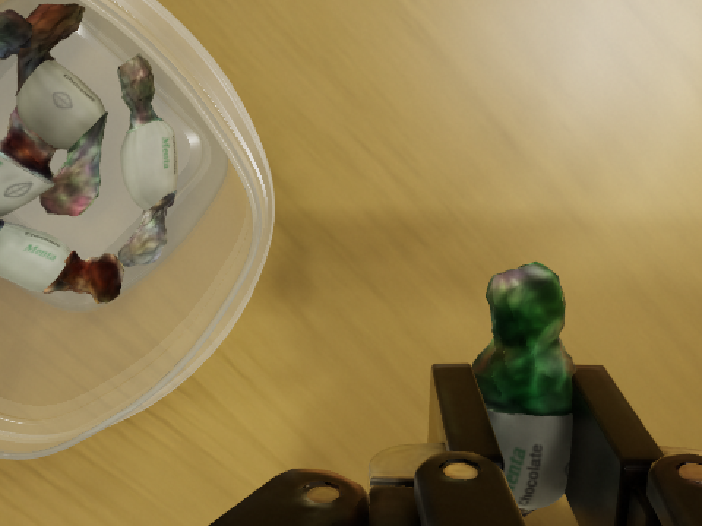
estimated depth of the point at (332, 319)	30.7 cm
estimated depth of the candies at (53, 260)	27.4 cm
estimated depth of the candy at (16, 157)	26.4 cm
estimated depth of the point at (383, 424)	32.0 cm
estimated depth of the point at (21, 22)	25.7 cm
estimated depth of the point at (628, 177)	29.3 cm
